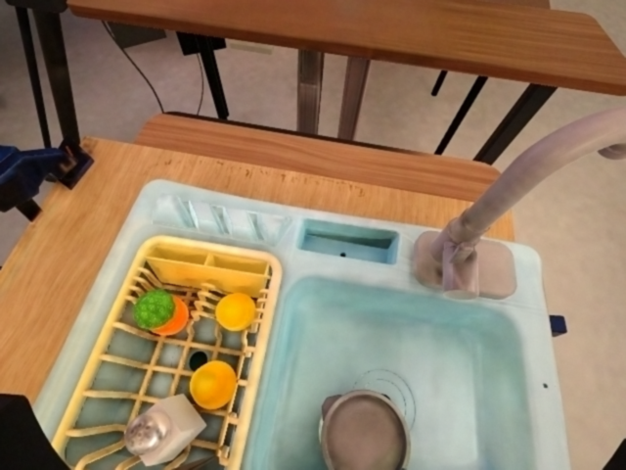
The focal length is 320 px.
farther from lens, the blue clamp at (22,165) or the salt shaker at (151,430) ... blue clamp
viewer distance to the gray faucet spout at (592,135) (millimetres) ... 165
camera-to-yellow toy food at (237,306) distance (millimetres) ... 263
